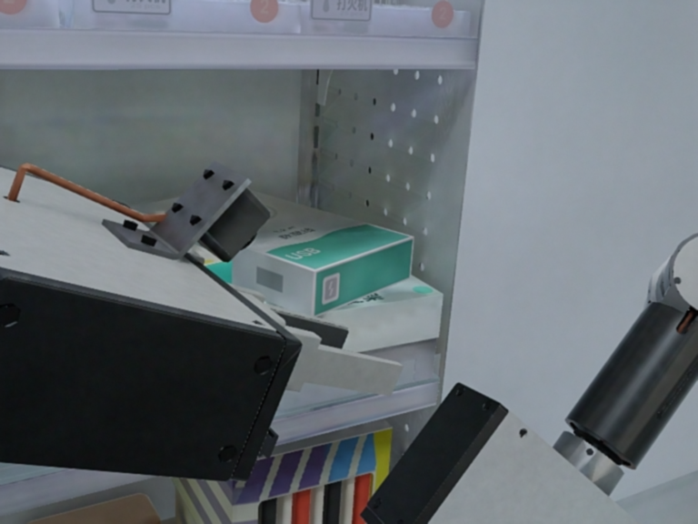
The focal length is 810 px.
Not the pixel distance, the real one: how far is pixel [174, 293] from pixel [203, 515], in cm?
40.5 cm.
Check: pixel [643, 412] nearer than 20 cm to camera?
No.
Could you tell me how far apart pixel [35, 426] and pixel [365, 244] really are, in cm?
34.1 cm.
Pixel [35, 426] or pixel [153, 272]: which one is farther away from the camera?
Pixel [153, 272].
